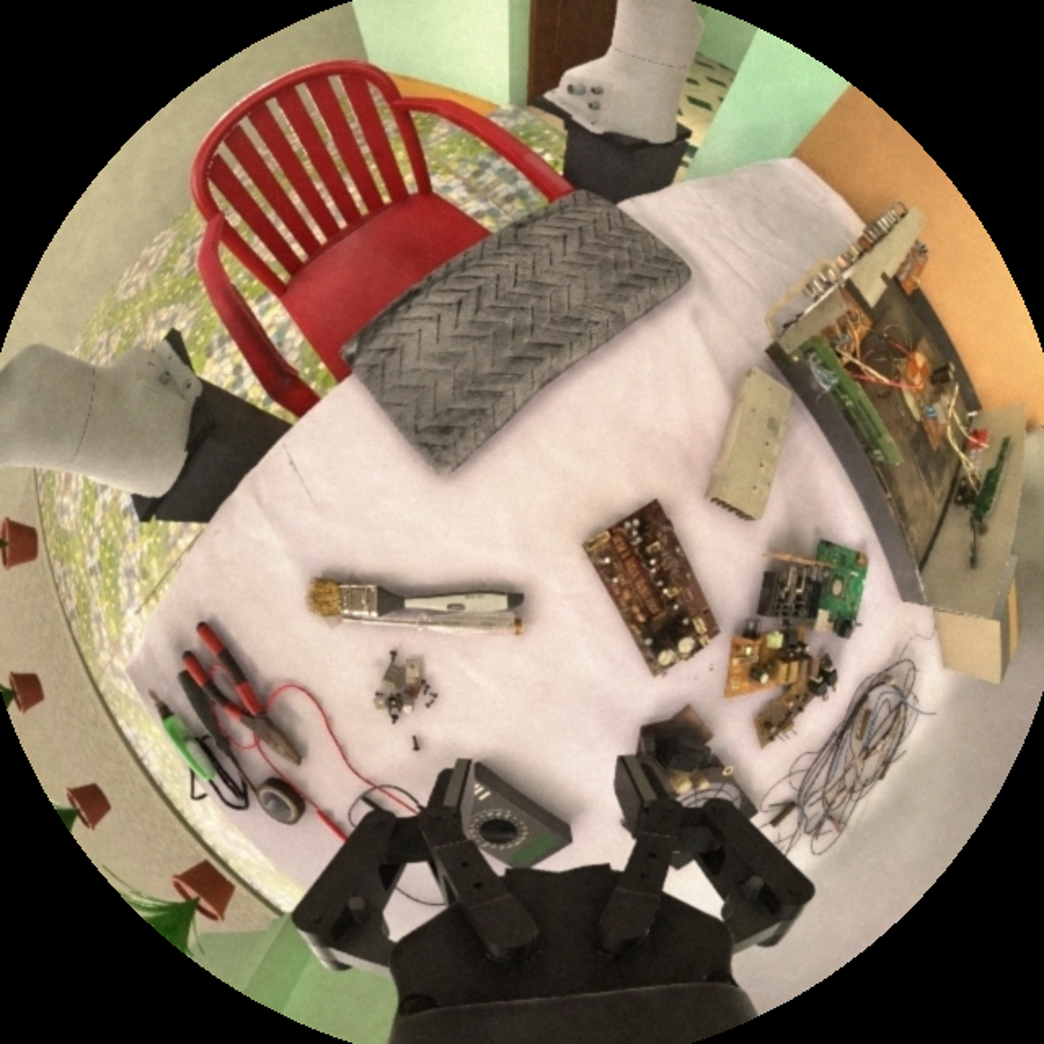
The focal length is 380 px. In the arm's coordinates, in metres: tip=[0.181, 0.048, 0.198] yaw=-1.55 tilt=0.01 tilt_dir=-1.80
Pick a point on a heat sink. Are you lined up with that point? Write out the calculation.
Heat sink: at (749, 496)
Spot straight below the gripper: (531, 659)
Error right in the picture ≈ 0.193 m
Error up in the picture ≈ 0.141 m
Picture right, in the arm's axes = (cos(yaw), sin(yaw)) = (cos(-1.55), sin(-1.55)) = (0.021, -1.000)
Picture up, in the arm's axes = (-sin(yaw), cos(yaw)) = (1.000, 0.021)
Move = error right × picture right + error up × picture up = 0.193 × (0.021, -1.000) + 0.141 × (1.000, 0.021) = (0.145, -0.190) m
Target = tip + move = (0.181, 0.048) + (0.145, -0.190) = (0.326, -0.142) m
Length of the move = √(0.145² + (-0.190)²) = 0.239 m
Lined up (within 0.02 m)? 0.239 ≥ 0.02, so no
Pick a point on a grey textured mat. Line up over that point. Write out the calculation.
Grey textured mat: at (465, 318)
Spot straight below the gripper: (531, 659)
Error right in the picture ≈ -0.058 m
Error up in the picture ≈ 0.301 m
Picture right, in the arm's axes = (cos(yaw), sin(yaw)) = (cos(-1.55), sin(-1.55)) = (0.021, -1.000)
Picture up, in the arm's axes = (-sin(yaw), cos(yaw)) = (1.000, 0.021)
Move = error right × picture right + error up × picture up = -0.058 × (0.021, -1.000) + 0.301 × (1.000, 0.021) = (0.300, 0.064) m
Target = tip + move = (0.181, 0.048) + (0.300, 0.064) = (0.481, 0.112) m
Length of the move = √(0.300² + 0.064²) = 0.307 m
Lined up before moving (within 0.02 m)? 0.307 ≥ 0.02, so no
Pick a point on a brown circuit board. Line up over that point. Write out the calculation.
Brown circuit board: at (658, 601)
Spot straight below the gripper: (531, 659)
Error right in the picture ≈ 0.111 m
Error up in the picture ≈ 0.050 m
Picture right, in the arm's axes = (cos(yaw), sin(yaw)) = (cos(-1.55), sin(-1.55)) = (0.021, -1.000)
Picture up, in the arm's axes = (-sin(yaw), cos(yaw)) = (1.000, 0.021)
Move = error right × picture right + error up × picture up = 0.111 × (0.021, -1.000) + 0.050 × (1.000, 0.021) = (0.052, -0.110) m
Target = tip + move = (0.181, 0.048) + (0.052, -0.110) = (0.233, -0.062) m
Length of the move = √(0.052² + (-0.110)²) = 0.122 m
Lined up before moving (within 0.02 m)? 0.122 ≥ 0.02, so no
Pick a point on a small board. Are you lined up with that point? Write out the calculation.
Small board: at (671, 752)
Spot straight below the gripper: (531, 659)
Error right in the picture ≈ 0.129 m
Error up in the picture ≈ -0.095 m
Picture right, in the arm's axes = (cos(yaw), sin(yaw)) = (cos(-1.55), sin(-1.55)) = (0.021, -1.000)
Picture up, in the arm's axes = (-sin(yaw), cos(yaw)) = (1.000, 0.021)
Move = error right × picture right + error up × picture up = 0.129 × (0.021, -1.000) + (-0.095) × (1.000, 0.021) = (-0.092, -0.131) m
Target = tip + move = (0.181, 0.048) + (-0.092, -0.131) = (0.089, -0.083) m
Length of the move = √((-0.092)² + (-0.131)²) = 0.160 m
Lined up (within 0.02 m)? 0.160 ≥ 0.02, so no
